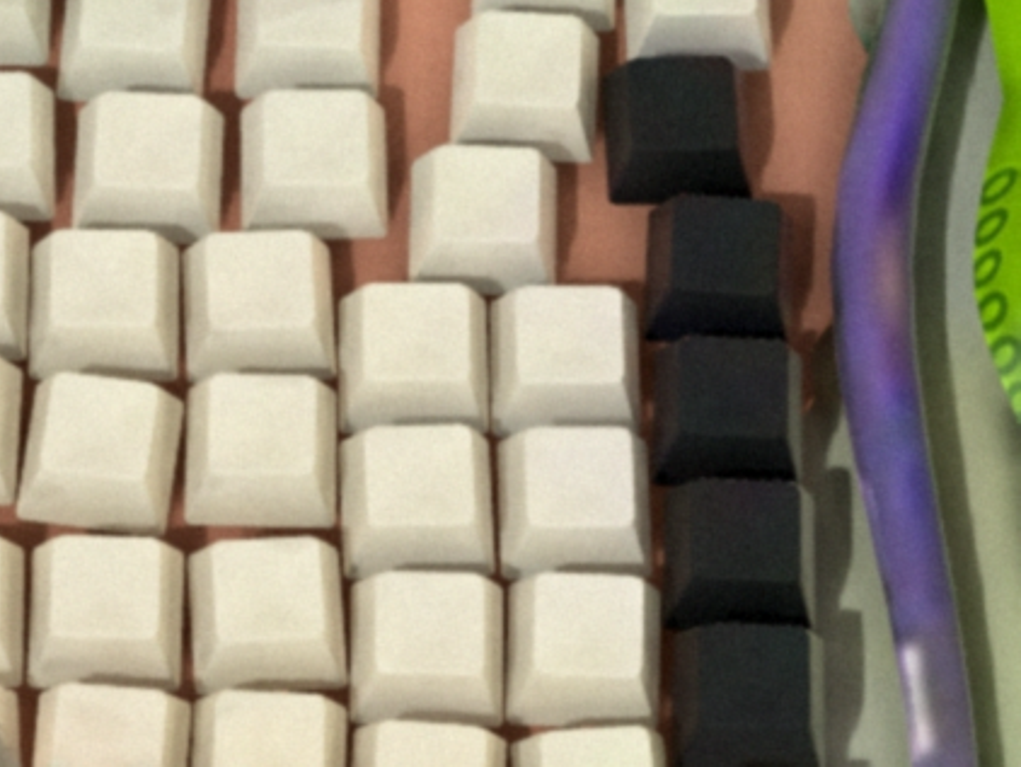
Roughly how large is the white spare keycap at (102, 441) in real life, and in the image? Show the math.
True size: about 1.8 cm
Edge pixels: (89, 527), (112, 377)
Apparent size = sqrt((112 - 89)^2 + (527 - 377)^2) = 152 px
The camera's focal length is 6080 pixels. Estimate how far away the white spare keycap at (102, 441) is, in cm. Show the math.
Distance from the camera = focal length * true size / apparent size = 6080 * 1.8 / 152 = 72.0 cm
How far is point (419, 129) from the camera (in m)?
0.733
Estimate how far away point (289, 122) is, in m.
0.723
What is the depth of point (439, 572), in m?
0.698
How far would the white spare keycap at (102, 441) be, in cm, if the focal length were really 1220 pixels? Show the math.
Distance from the camera = focal length * true size / apparent size = 1220 * 1.8 / 152 = 14.4 cm
